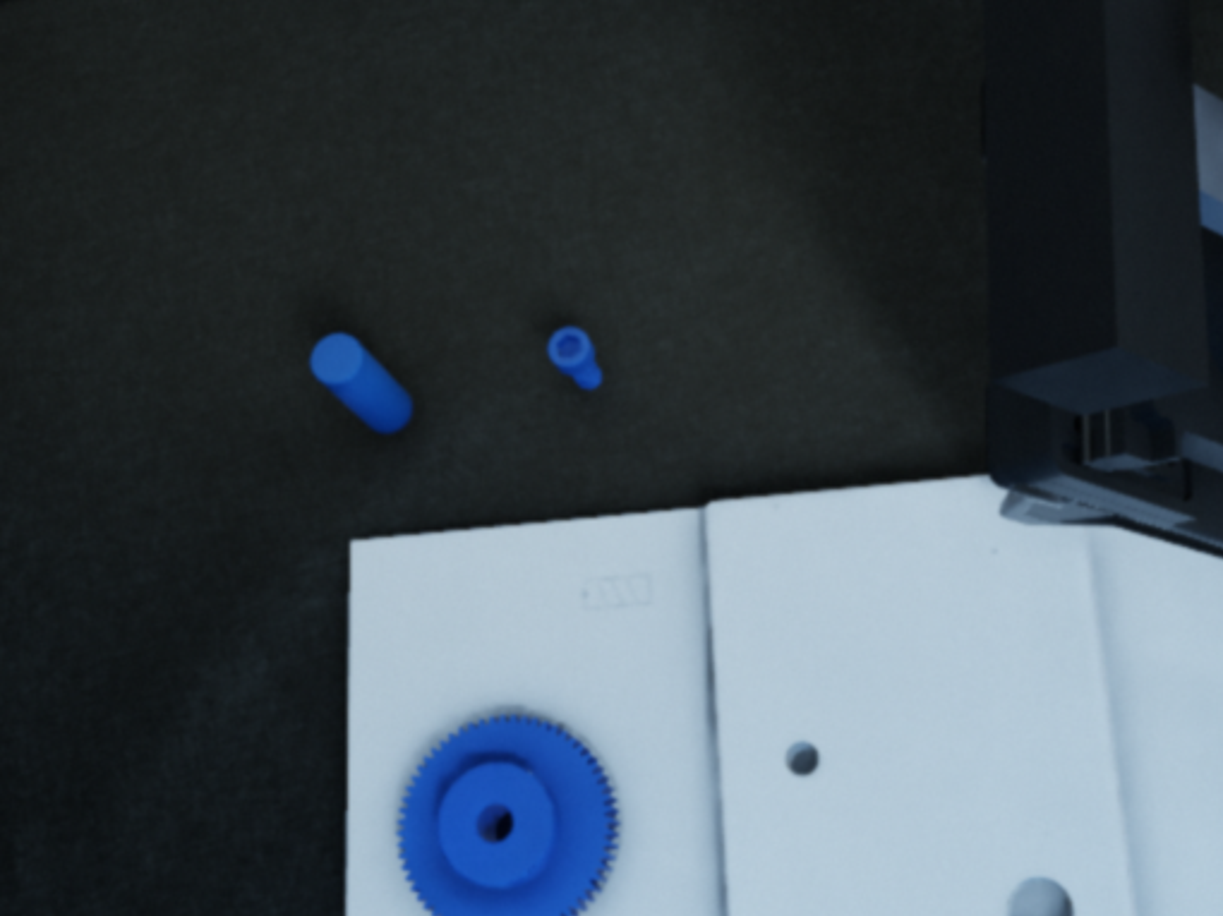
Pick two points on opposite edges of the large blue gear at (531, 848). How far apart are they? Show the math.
Physical size ≈ 6.1 cm
Opposite edges: (420, 764), (592, 894)
Apparent size = sqrt((592 - 420)^2 + (894 - 764)^2) = 216 px
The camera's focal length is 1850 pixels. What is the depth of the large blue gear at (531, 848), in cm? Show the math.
Depth = focal length * physical size / apparent size = 1850 * 6.1 / 216 = 52.2 cm
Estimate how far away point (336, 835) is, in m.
0.54
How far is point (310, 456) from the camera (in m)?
0.58
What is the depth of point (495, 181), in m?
0.60
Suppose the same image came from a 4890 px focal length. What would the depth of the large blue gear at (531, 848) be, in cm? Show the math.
Depth = focal length * physical size / apparent size = 4890 * 6.1 / 216 = 138.1 cm
